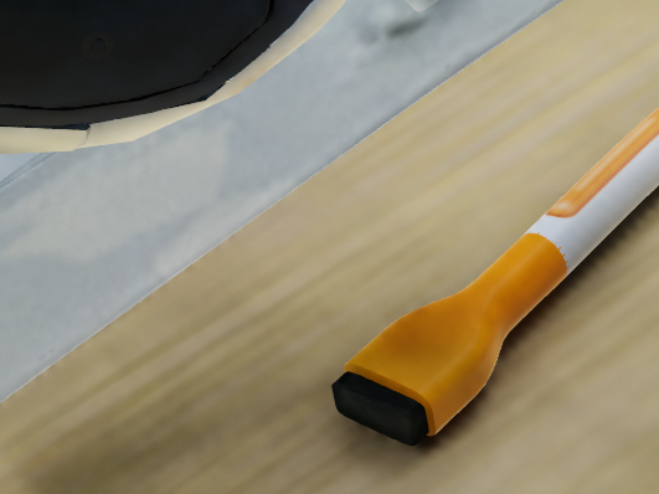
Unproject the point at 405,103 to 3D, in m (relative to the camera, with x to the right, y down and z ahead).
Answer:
(0.012, -0.023, 0.490)

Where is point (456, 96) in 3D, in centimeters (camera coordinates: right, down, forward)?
(2.4, -2.8, 57.4)

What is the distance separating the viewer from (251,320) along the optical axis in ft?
1.75

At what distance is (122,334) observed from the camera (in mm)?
536

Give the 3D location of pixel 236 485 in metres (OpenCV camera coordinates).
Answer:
(-0.015, 0.039, 0.502)

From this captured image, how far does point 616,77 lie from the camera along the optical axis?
1.874ft

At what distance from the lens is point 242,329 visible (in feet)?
1.75

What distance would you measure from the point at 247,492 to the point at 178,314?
1.91 inches

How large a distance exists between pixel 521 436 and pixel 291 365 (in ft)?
0.15

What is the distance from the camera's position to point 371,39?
481 millimetres

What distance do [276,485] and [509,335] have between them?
50 mm

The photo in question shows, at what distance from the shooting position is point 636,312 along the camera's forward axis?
520mm

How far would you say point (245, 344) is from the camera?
1.734 feet

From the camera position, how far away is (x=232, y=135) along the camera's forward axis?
47.6cm

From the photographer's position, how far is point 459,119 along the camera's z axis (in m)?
0.57

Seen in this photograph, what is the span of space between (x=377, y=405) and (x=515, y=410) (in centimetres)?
2.4

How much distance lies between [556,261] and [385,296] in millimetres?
32

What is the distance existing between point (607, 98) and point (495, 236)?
0.04m
